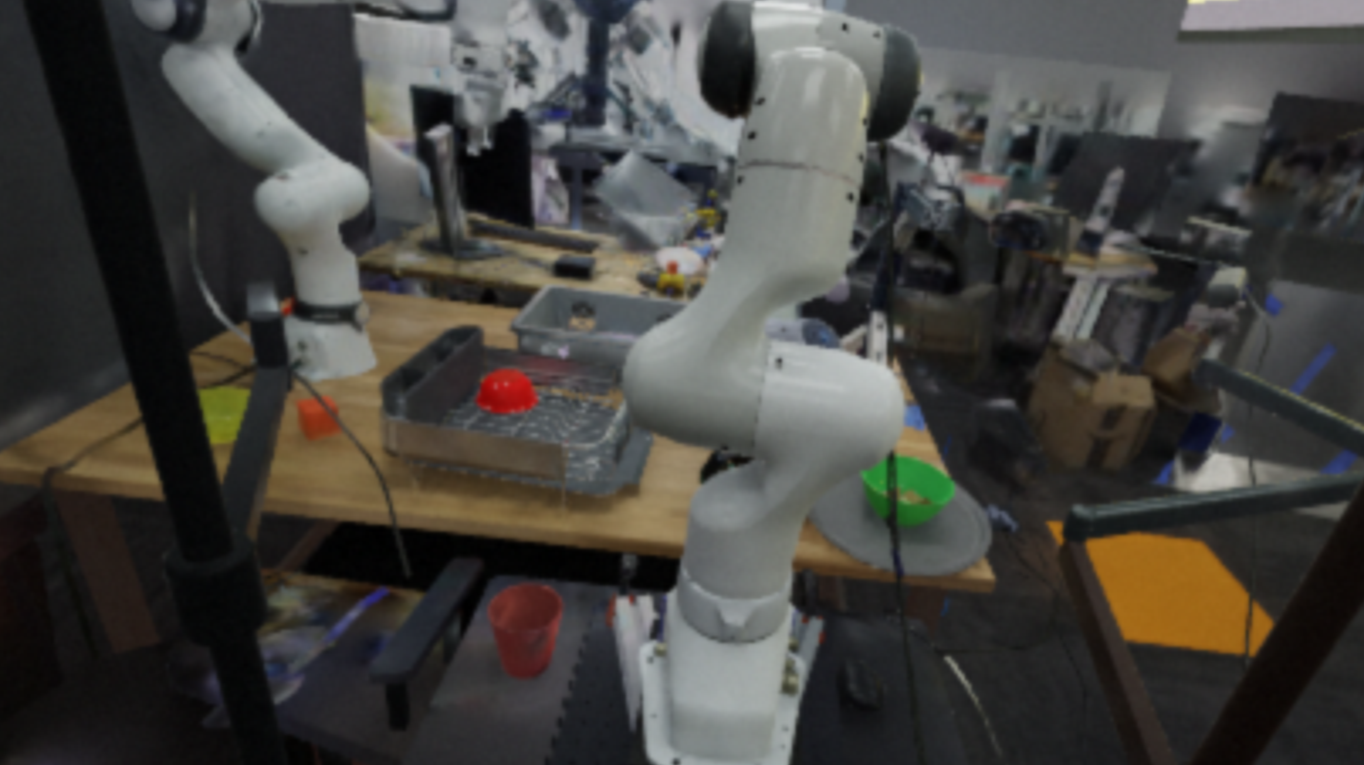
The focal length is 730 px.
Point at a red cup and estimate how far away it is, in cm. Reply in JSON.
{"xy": [522, 654], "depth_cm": 81.6}
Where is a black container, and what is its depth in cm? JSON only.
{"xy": [418, 404], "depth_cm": 113.7}
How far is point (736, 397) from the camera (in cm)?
61.1
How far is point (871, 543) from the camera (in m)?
1.175
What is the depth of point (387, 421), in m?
1.103
